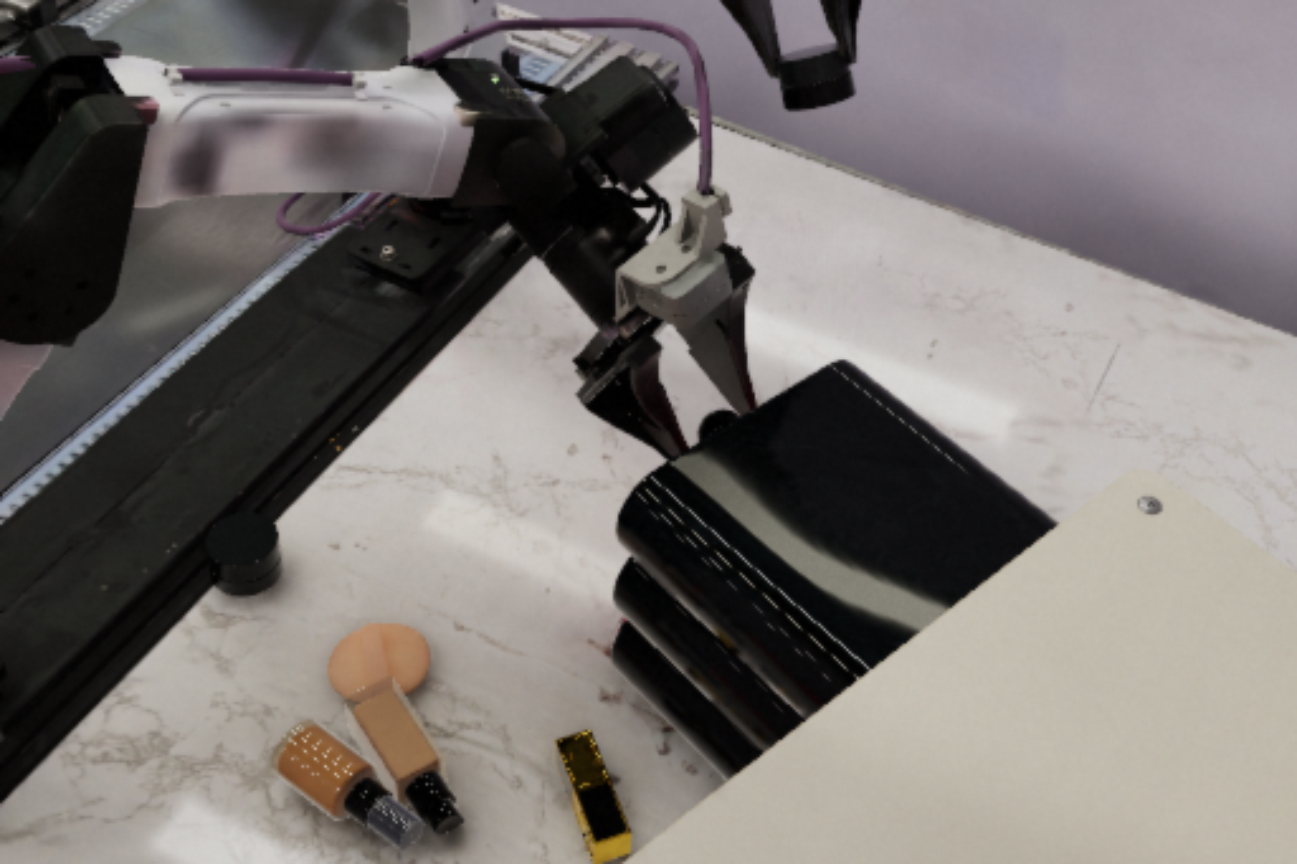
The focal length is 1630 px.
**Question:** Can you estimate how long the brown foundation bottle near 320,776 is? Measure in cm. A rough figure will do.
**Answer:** 7cm

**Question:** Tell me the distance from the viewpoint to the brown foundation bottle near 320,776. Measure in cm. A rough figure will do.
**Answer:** 94cm

